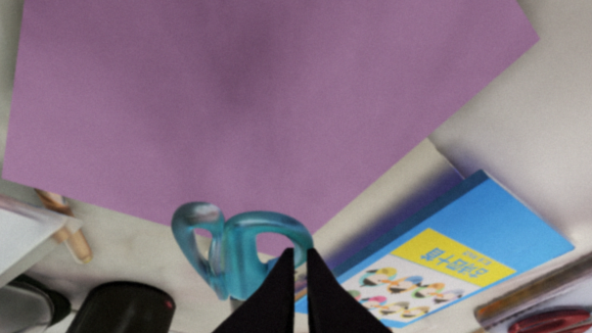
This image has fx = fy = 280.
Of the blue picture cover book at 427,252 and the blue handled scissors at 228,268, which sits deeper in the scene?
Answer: Of the blue picture cover book at 427,252 and the blue handled scissors at 228,268, the more distant from the viewpoint is the blue picture cover book.
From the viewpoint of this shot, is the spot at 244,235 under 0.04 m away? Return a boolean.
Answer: false
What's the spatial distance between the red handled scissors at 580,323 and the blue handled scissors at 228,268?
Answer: The red handled scissors at 580,323 and the blue handled scissors at 228,268 are 0.397 m apart.
